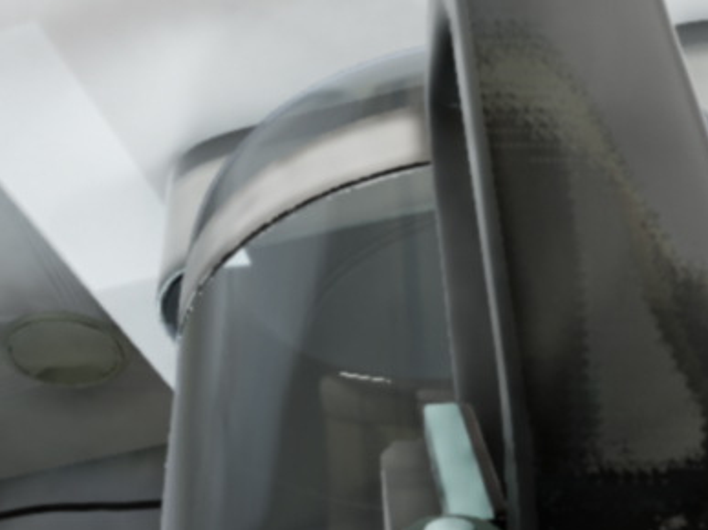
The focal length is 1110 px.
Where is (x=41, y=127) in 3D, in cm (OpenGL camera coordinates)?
(-9.6, 4.2, -34.3)

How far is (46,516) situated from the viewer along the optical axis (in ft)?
2.488

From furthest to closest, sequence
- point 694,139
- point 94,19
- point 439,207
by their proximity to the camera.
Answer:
point 94,19
point 439,207
point 694,139

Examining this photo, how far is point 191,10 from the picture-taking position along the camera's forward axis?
1.021 feet

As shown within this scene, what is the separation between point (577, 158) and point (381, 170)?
3.35 inches

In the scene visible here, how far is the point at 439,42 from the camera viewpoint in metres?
0.195

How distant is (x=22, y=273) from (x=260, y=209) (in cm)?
40.3

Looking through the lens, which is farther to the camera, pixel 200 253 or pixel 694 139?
pixel 200 253

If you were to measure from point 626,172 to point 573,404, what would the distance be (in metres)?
0.031

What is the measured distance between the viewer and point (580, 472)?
0.364 feet

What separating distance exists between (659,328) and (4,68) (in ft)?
0.836

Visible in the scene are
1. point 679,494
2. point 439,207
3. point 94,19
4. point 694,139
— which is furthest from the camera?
point 94,19

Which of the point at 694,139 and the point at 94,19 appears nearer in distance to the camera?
the point at 694,139

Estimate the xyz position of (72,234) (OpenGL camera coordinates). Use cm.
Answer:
(-9.6, 1.0, -38.1)

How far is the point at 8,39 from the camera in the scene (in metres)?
0.317

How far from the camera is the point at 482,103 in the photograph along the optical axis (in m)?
0.142

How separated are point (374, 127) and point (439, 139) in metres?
0.020

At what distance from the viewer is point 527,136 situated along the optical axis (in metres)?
0.136

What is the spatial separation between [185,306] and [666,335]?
147 mm

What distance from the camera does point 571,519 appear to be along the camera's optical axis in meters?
0.110

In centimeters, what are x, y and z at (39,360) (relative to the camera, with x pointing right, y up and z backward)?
(-18.5, -5.7, -65.6)

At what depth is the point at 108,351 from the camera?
0.651 metres

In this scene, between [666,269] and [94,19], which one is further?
[94,19]
